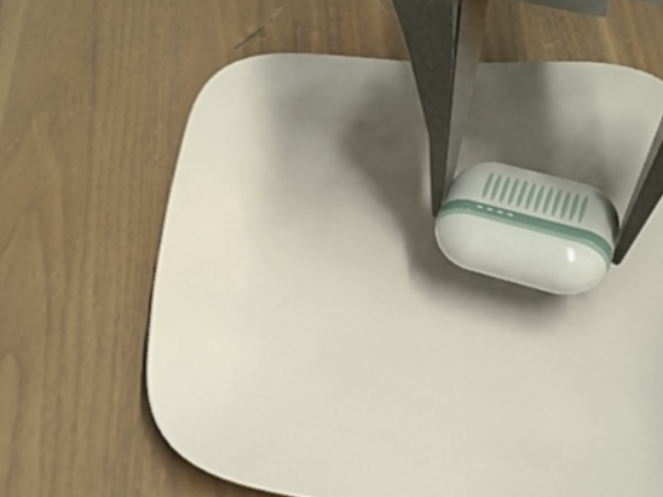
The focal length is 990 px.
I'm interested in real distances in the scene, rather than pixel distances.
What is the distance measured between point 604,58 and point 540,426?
211 mm

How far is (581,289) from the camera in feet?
1.108

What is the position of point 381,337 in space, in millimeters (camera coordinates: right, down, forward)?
(18, 33, 362)

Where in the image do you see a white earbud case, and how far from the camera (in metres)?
[541,253], 0.333 metres

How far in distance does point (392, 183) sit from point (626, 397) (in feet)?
0.420

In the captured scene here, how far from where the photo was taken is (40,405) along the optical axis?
1.136 feet

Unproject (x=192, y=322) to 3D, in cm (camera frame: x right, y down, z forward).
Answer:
(-5.0, 2.7, 35.1)

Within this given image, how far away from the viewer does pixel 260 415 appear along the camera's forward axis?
329 mm

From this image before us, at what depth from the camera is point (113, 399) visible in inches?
13.74

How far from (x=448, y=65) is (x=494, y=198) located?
0.057 meters

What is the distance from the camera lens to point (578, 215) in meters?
0.342

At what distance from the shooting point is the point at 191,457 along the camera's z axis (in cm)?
30.7

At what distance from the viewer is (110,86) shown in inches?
17.91

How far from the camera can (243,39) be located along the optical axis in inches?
18.84
